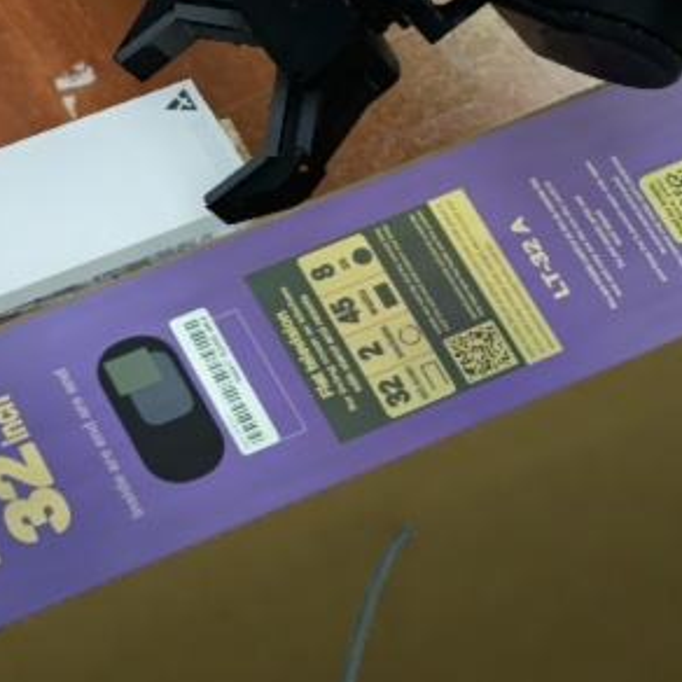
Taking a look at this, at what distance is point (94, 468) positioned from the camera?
1.680m

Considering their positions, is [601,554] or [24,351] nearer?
[24,351]

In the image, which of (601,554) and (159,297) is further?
(601,554)

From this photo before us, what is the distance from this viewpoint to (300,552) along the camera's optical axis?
67.55 inches

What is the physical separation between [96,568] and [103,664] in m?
0.074

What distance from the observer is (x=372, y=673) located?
185.2 cm

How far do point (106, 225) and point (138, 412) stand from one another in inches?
5.31

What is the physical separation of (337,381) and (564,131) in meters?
0.187

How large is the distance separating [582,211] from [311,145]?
13.7cm

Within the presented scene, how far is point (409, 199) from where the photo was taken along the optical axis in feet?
5.797

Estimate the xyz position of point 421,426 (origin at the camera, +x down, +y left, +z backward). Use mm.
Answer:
(40, -38, -1699)

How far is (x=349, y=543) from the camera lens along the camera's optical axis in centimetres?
173.2

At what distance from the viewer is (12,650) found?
1.657 metres

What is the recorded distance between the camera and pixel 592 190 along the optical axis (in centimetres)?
177.4

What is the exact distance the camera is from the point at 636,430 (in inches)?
70.27

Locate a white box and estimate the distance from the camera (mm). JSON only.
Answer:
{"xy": [136, 166], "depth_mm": 1816}

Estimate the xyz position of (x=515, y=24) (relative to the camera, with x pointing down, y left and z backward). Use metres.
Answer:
(-0.154, -0.085, -1.749)
